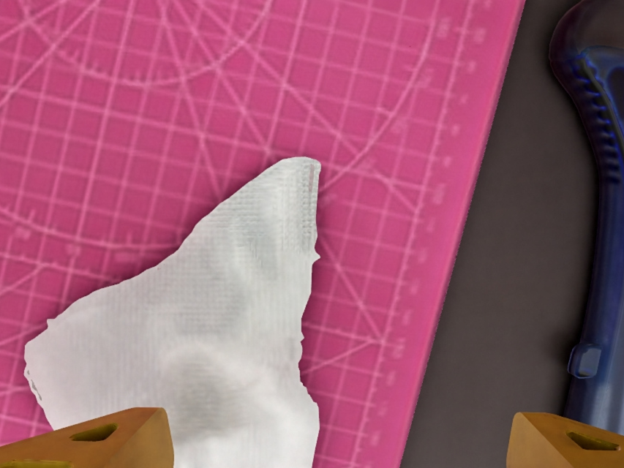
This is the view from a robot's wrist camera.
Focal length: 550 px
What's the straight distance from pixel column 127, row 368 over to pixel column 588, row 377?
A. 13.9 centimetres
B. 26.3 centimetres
A
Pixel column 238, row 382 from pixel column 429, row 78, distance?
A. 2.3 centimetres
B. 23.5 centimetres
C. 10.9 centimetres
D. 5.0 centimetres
C
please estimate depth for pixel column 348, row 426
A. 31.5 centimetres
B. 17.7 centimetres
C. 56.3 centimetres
B
